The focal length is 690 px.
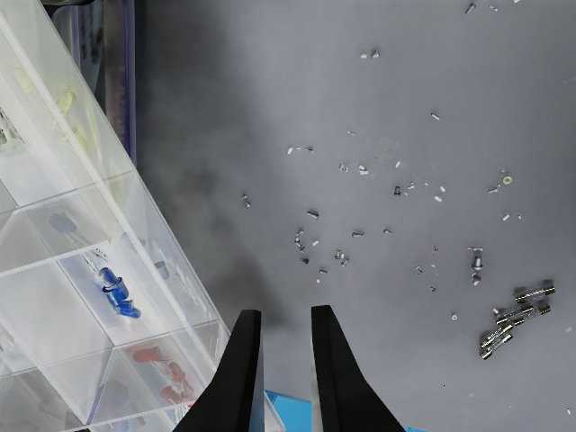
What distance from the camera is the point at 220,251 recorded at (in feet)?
1.081

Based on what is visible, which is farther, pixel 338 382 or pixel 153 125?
pixel 153 125

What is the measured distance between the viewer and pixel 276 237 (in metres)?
0.325

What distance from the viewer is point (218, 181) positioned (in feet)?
1.009

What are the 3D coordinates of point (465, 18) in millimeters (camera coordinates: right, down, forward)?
(69, -76, 265)

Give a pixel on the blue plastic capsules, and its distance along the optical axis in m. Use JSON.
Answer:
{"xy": [114, 297], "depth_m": 0.240}

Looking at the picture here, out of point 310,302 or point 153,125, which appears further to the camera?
point 310,302

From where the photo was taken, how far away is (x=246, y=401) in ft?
0.425

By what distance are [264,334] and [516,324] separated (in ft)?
0.421

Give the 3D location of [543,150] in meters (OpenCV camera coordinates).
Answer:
(0.112, -0.029, 0.300)

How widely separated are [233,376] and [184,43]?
6.68 inches

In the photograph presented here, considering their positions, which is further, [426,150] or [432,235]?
[432,235]

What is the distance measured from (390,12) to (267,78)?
55mm

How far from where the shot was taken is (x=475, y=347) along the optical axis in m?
0.363

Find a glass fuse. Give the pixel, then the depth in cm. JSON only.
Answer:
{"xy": [550, 289], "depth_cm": 33.6}

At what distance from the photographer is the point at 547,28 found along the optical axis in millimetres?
267

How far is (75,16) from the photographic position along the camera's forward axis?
0.784ft

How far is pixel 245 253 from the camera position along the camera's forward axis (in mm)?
330

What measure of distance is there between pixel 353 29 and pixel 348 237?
101 millimetres
